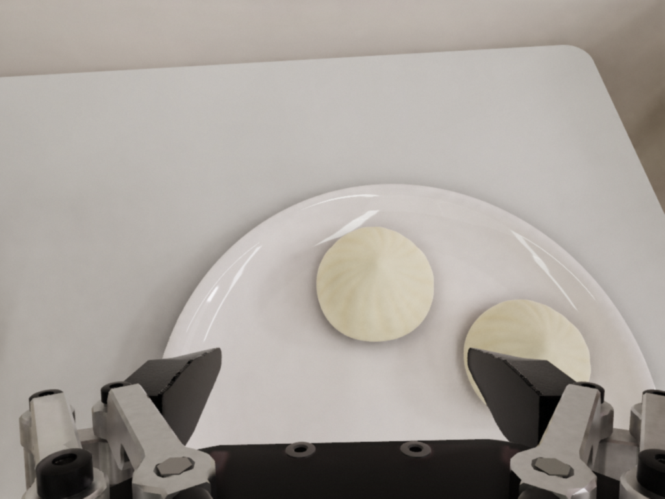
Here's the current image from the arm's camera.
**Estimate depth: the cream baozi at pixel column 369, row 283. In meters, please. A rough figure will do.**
about 0.31 meters

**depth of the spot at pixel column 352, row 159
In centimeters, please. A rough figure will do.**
about 41 centimeters

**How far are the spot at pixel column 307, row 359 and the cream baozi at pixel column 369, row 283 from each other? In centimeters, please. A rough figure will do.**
about 7 centimeters

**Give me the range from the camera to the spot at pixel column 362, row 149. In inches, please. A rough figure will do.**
about 17 inches

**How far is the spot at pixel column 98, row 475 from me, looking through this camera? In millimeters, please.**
about 64 millimeters

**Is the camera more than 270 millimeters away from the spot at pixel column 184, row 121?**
yes

